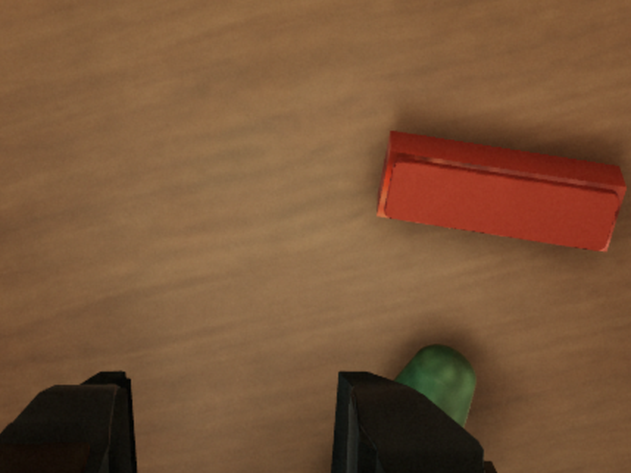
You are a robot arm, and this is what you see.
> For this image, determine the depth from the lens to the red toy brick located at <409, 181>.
roughly 0.259 m
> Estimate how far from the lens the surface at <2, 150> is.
roughly 0.273 m
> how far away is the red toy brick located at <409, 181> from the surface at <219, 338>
roughly 0.064 m
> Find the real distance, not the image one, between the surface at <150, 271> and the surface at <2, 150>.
roughly 0.042 m
